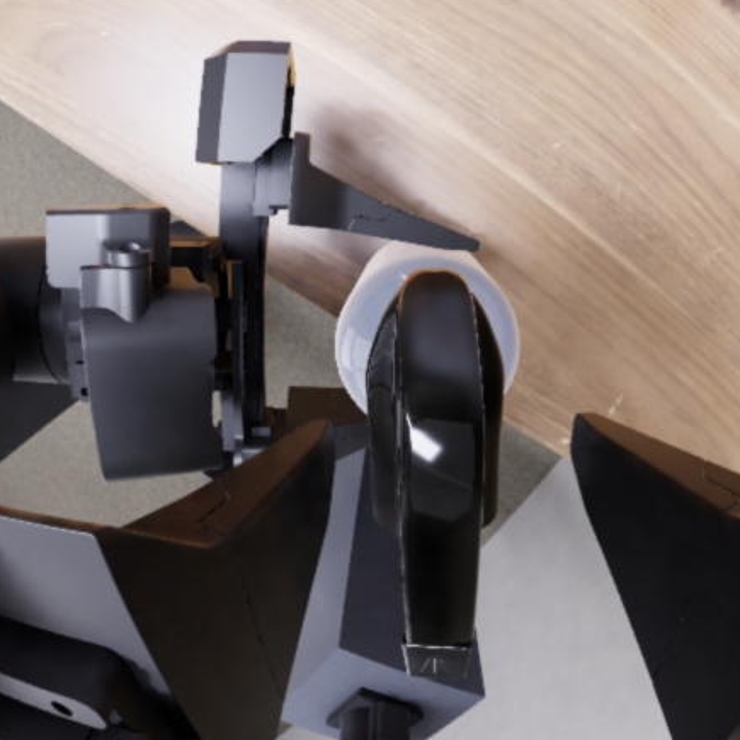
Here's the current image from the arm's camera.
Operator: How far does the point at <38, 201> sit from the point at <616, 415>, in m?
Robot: ~1.40 meters
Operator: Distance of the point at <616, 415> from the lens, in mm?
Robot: Maybe 275 millimeters.
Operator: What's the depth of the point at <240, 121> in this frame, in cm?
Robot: Roughly 14 centimeters.
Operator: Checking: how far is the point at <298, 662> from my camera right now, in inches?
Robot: Estimated at 17 inches.
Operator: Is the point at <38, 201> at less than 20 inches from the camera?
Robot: nope
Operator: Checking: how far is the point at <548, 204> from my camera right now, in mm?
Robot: The point at <548, 204> sits about 238 millimeters away.
